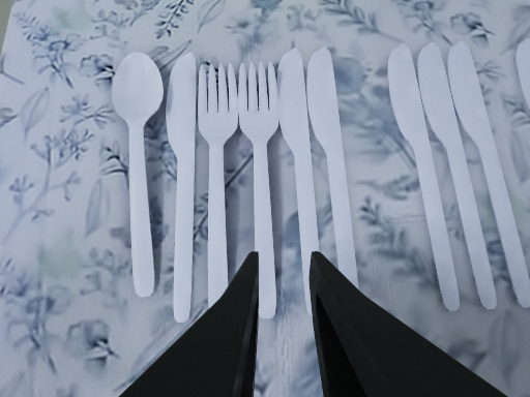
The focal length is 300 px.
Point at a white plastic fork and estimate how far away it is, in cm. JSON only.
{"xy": [260, 132], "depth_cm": 18.5}
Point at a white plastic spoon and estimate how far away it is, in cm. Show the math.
Position in the image: (140, 103)
Edges: (137, 51), (137, 294)
Apparent size = 294 − 51 = 243 px
Physical size ≈ 15.3 cm
Distance = focal length × physical size ÷ apparent size = 300 × 15.3 ÷ 243 = 18.9 cm
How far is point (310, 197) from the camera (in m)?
0.18
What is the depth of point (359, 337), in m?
0.06
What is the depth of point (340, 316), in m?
0.07
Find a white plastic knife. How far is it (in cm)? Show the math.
Position in the image: (181, 71)
Edges: (176, 320), (182, 56)
Apparent size = √((182 − 176)² + (320 − 56)²) = 264 px
Physical size ≈ 16.7 cm
Distance = focal length × physical size ÷ apparent size = 300 × 16.7 ÷ 264 = 19.0 cm
